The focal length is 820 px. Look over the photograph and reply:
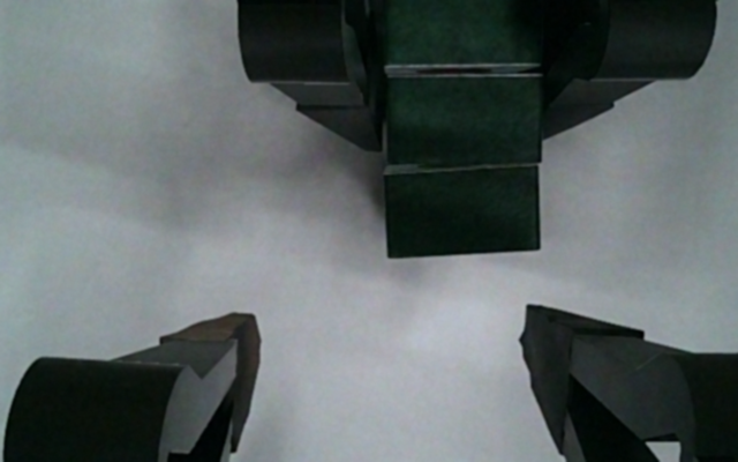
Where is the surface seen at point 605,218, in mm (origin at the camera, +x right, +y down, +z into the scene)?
(68, -3, 234)

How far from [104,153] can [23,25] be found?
1.64 inches

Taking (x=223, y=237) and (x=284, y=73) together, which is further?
(x=223, y=237)

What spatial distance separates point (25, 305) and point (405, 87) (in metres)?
0.135

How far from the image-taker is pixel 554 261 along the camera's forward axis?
0.775 feet

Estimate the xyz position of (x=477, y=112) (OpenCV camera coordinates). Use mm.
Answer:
(25, -27, 188)

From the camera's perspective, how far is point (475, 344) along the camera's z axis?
0.789 feet

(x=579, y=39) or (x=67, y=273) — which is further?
(x=67, y=273)

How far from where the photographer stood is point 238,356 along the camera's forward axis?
0.161m

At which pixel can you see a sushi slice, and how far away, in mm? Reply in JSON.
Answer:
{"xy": [460, 200], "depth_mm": 191}

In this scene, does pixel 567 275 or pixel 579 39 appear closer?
pixel 579 39

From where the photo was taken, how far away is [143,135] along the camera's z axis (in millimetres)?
235

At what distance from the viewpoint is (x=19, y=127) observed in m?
0.236

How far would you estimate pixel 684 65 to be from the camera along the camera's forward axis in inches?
6.05

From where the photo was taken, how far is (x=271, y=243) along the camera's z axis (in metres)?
0.238

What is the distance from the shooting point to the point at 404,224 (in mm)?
192

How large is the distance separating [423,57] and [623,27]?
0.162 feet

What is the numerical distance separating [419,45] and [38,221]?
0.127m
